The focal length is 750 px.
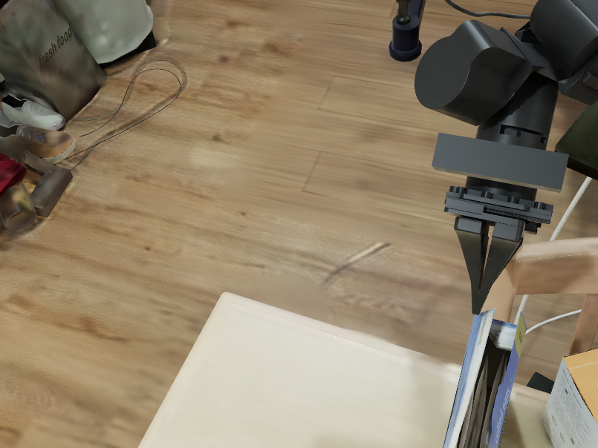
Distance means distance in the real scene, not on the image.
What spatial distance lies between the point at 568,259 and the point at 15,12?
164.8cm

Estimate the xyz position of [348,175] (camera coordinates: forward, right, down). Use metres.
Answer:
(2.000, 0.131, -0.129)

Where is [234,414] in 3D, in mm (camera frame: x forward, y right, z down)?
(807, -69, 203)

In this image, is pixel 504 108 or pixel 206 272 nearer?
pixel 504 108

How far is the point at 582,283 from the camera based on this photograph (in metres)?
0.794

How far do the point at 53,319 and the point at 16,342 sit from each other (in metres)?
0.097

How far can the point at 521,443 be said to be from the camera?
763 mm

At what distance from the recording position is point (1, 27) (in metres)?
1.915

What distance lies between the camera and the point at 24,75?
2.085 metres

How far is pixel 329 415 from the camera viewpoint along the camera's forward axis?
31.37 inches

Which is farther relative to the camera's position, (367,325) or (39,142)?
(39,142)

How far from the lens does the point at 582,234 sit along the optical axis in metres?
1.818

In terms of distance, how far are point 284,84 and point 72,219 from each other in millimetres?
734

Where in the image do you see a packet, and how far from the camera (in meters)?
(481, 390), 0.682 meters

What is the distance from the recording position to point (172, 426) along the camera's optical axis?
804 millimetres

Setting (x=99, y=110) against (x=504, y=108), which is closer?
(x=504, y=108)

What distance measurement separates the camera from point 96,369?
1.707 m

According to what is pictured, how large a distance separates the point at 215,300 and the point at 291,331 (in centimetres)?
95.4
